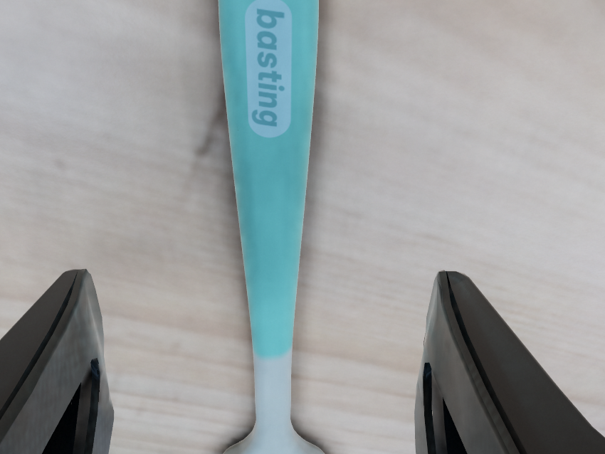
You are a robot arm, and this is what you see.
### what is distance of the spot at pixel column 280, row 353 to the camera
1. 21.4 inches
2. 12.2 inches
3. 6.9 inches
3

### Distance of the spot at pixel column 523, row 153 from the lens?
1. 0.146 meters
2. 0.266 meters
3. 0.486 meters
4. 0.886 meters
1

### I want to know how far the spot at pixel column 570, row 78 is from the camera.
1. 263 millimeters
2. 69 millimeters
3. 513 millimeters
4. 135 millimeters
4

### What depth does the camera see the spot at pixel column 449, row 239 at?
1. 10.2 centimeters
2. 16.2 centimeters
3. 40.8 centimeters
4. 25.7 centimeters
2

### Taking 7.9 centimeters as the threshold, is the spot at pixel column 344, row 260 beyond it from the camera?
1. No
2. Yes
2

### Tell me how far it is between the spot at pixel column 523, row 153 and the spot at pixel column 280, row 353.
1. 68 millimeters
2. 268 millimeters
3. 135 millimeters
1

